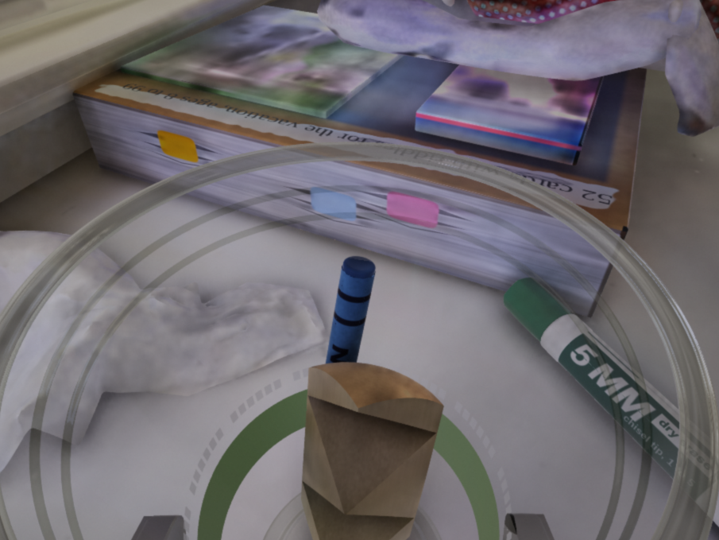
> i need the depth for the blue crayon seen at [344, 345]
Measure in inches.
4.9
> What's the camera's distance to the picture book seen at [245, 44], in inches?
13.3
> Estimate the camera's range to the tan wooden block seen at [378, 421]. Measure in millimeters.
123
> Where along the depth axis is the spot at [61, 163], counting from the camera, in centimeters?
32.6
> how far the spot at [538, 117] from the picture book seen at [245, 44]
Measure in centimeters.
19.9
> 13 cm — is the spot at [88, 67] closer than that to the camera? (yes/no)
no
